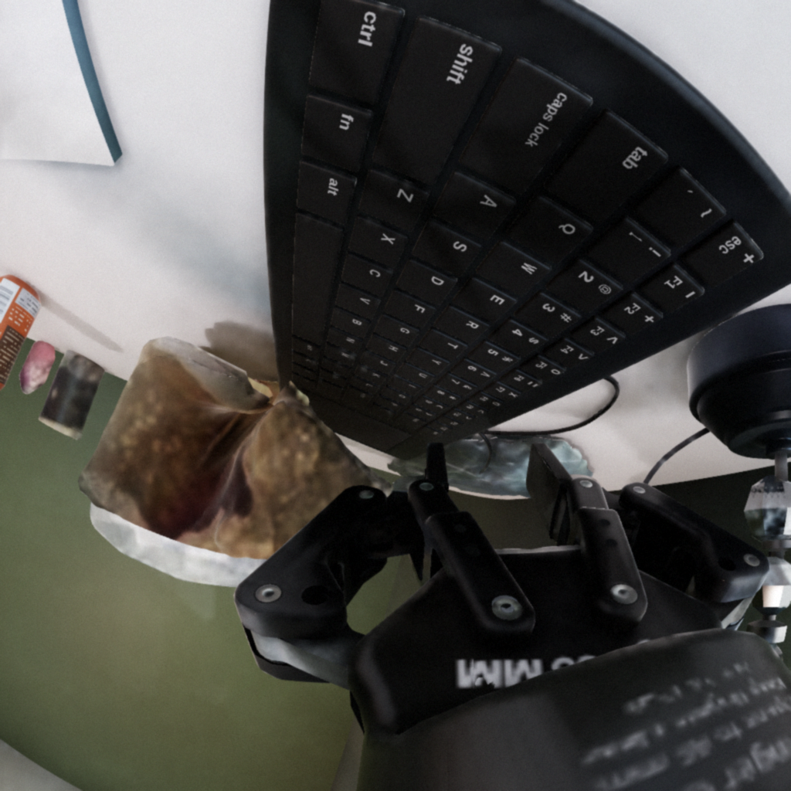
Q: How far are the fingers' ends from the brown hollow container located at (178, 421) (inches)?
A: My estimate: 7.3 inches.
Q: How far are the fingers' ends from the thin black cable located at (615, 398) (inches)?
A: My estimate: 3.5 inches.
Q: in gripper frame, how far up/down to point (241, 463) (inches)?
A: For the arm to point straight at point (241, 463), its up/down shift in the gripper's own frame is 0.7 inches down.
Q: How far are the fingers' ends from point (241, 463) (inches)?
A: My estimate: 5.2 inches.
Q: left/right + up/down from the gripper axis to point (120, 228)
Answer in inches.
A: Shift 7.3 inches to the left and 4.6 inches up.
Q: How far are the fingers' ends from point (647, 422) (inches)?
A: My estimate: 5.1 inches.
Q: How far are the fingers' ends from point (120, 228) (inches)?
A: My estimate: 8.6 inches.
